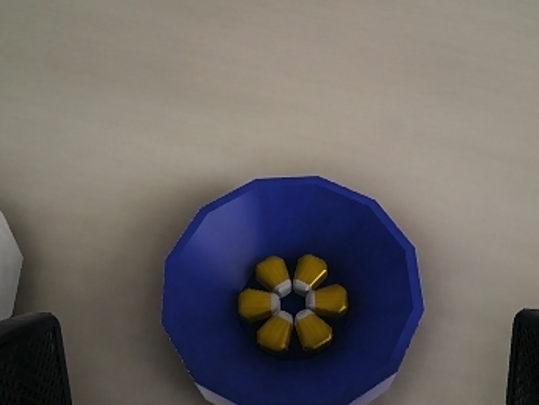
Q1. State the lateral offset of the spot at pixel [389, 346] with respect to the gripper tips.
A. right: 0.8in
B. left: 0.8in
A1. A. right: 0.8in

Q2. how far is the hand from the yellow tapered block at [306, 273] at the finger tips
A. 2.9in
B. 1.6in
A2. B. 1.6in

Q3. how far is the spot at pixel [155, 228] in front of gripper along the direction its pointing
A. 10.2in
B. 4.9in
C. 1.1in
D. 2.4in
A3. D. 2.4in

